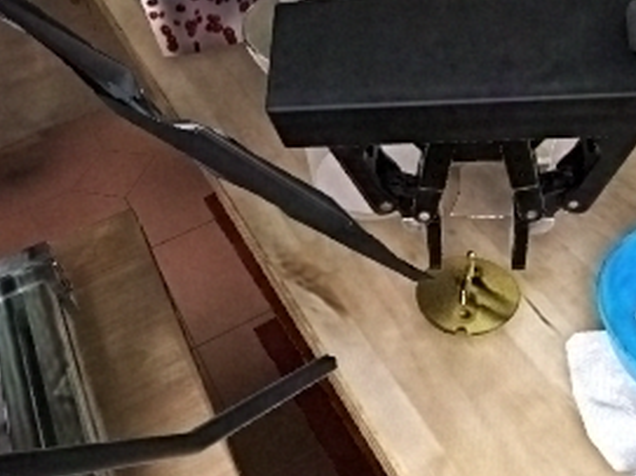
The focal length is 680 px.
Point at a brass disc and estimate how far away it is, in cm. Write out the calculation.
Location: (463, 303)
Edges: (424, 316), (508, 274)
Size in pixels = √((508 - 424)² + (316 - 274)²) = 94 px
Real size ≈ 5.7 cm
Distance = focal length × real size / size in pixels = 680 × 5.7 / 94 = 41.2 cm
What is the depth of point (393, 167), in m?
0.336
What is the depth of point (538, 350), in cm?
36.4
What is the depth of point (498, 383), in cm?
35.4
